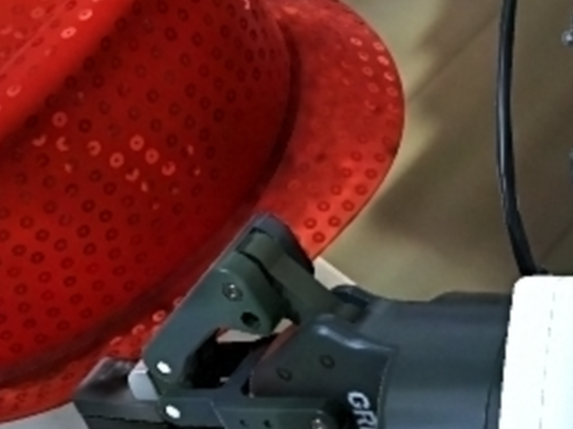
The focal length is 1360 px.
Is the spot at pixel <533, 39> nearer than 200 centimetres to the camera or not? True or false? True
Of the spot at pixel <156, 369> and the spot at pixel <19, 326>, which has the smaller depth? spot at pixel <156, 369>
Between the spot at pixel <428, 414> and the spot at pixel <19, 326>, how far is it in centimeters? 17.7
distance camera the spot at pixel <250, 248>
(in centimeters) 36.4
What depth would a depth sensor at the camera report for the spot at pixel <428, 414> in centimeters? 33.3
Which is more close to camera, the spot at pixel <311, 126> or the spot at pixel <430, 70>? spot at pixel <311, 126>
